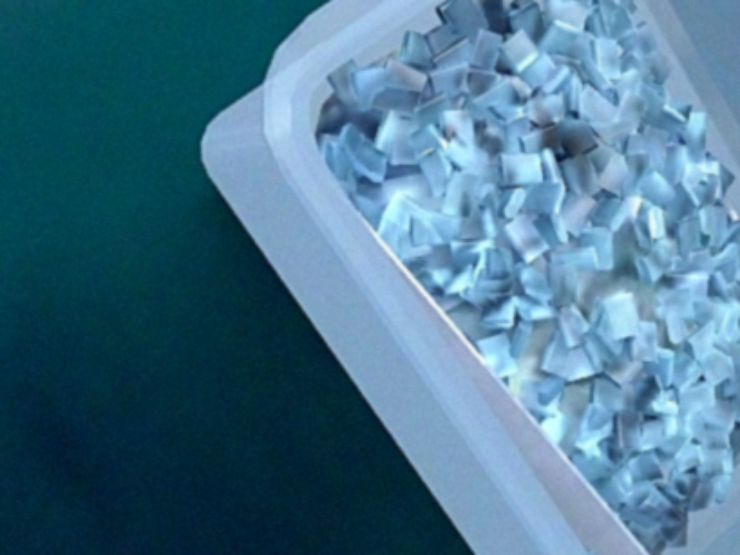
The camera depth at the surface at x=297, y=317 is 33 cm.
In the real scene, the surface at x=297, y=317 and the surface at x=185, y=308 are separated by 3 cm, point to point.
From the lens, the surface at x=588, y=159 is about 33 cm away.
As far as I can tell, the surface at x=185, y=308 is 32 cm from the camera.
In this image, the depth of the surface at x=512, y=378 is roughly 34 cm.
The estimated distance from the surface at x=536, y=342 to the surface at x=722, y=498 is 8 cm.
